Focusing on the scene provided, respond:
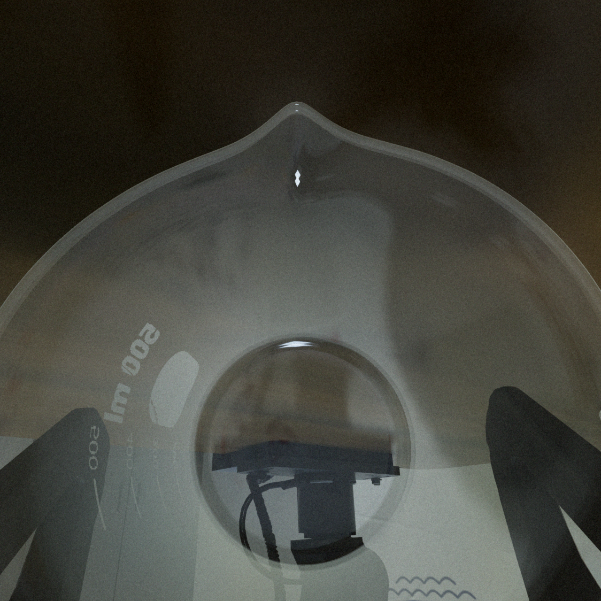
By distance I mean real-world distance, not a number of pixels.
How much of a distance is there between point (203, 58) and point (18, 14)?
29 millimetres

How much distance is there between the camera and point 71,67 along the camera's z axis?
0.076 meters

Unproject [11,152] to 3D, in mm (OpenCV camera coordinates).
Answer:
(-62, -32, 93)

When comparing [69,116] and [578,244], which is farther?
[578,244]

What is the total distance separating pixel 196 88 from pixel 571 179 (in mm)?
89

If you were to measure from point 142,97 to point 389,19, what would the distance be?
0.152ft

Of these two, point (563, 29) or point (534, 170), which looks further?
point (534, 170)

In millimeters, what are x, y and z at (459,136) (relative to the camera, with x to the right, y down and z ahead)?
(34, -35, 92)

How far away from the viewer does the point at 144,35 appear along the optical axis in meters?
0.071

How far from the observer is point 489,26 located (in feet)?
0.234

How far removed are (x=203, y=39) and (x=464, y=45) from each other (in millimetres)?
44

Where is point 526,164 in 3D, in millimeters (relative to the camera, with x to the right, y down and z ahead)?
(52, -32, 100)

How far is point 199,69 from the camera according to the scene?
0.252ft

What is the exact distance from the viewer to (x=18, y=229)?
11.6 centimetres

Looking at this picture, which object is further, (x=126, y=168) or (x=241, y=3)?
(x=126, y=168)

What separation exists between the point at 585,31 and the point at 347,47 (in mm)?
40

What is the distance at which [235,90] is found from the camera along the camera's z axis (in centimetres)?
8.1

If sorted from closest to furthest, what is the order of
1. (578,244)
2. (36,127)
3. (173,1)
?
(173,1) < (36,127) < (578,244)

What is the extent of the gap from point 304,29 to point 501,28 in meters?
0.033

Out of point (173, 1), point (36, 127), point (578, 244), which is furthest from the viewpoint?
point (578, 244)

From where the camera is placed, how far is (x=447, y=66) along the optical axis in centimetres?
7.8

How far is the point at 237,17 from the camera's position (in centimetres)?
6.9

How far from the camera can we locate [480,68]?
78 millimetres
